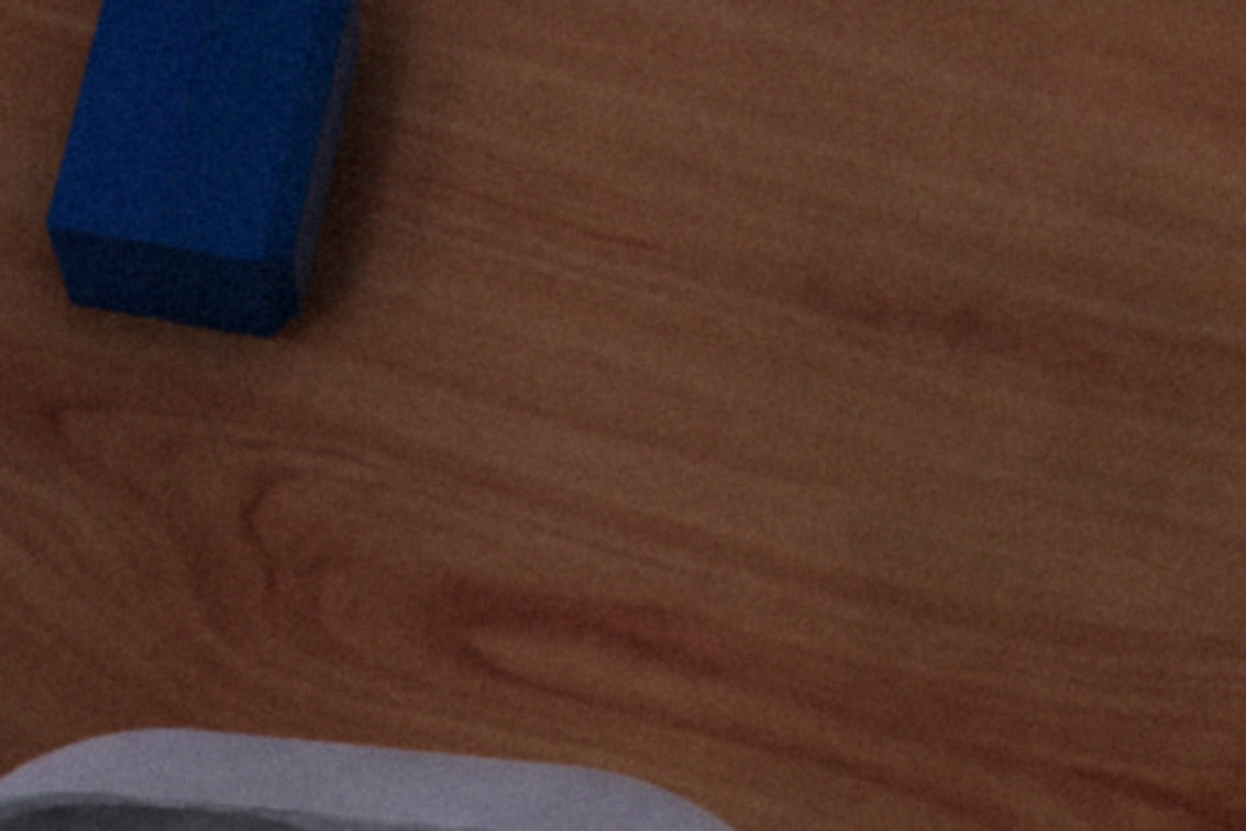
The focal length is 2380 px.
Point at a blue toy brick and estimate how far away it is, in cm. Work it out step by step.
Position in the image: (204, 81)
Edges: (71, 120), (331, 178)
Span in the image = √((331 − 71)² + (178 − 120)²) = 266 px
Physical span ≈ 4.9 cm
Distance from the camera = focal length × physical span / span in the image = 2380 × 4.9 / 266 = 43.8 cm
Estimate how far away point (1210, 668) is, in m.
0.414
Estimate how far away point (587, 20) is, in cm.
45.5
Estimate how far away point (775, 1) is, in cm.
45.5
